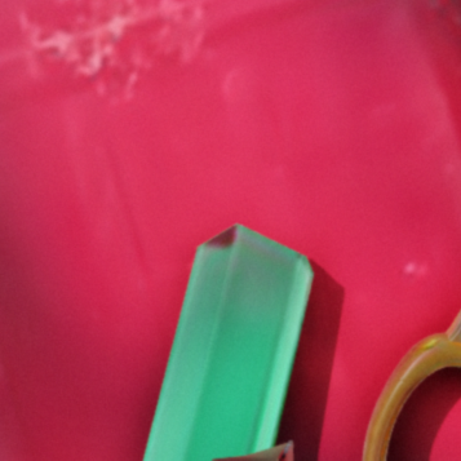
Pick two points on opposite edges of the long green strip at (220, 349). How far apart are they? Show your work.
True size ≈ 2.8 cm
Edge pixels: (174, 338), (292, 367)
Size in the image = √((292 - 174)² + (367 - 338)²) = 122 px
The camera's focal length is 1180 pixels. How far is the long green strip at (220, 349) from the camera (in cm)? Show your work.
Distance = focal length · true size / size in the image = 1180 · 2.8 / 122 = 27.1 cm
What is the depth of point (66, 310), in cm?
27.4
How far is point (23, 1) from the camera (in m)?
0.274
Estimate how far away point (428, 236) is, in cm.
27.5
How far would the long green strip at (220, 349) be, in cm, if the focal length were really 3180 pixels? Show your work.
Distance = focal length · true size / size in the image = 3180 · 2.8 / 122 = 73.0 cm
